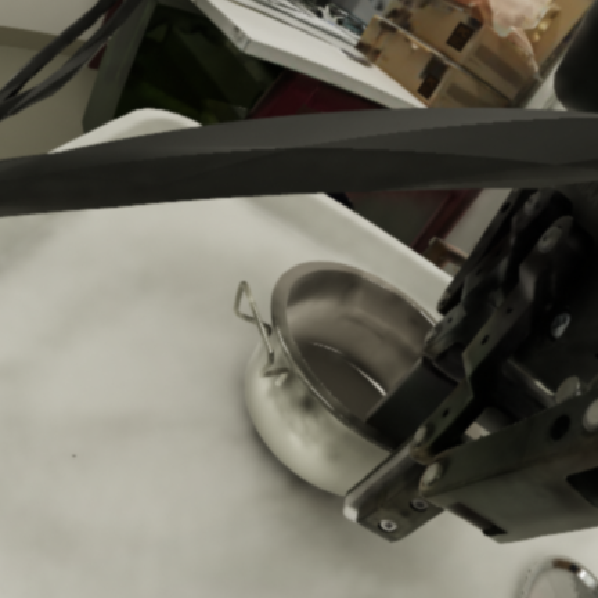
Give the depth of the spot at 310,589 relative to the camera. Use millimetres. 159 mm
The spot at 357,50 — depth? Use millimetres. 1266 mm
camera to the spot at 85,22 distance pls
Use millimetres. 142 mm
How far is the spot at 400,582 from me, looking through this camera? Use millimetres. 178 mm
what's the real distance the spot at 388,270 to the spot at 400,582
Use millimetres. 202 mm
